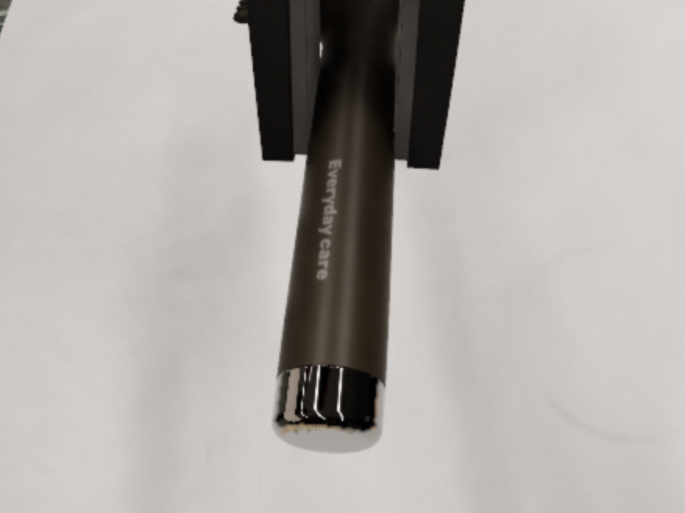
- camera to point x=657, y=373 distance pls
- Depth: 27.6 centimeters.
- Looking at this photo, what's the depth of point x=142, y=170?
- It's roughly 33.1 centimeters from the lens.
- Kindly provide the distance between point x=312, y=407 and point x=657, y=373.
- Straight line: 23.3 centimeters.
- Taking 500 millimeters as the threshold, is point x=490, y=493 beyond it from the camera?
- Nope.
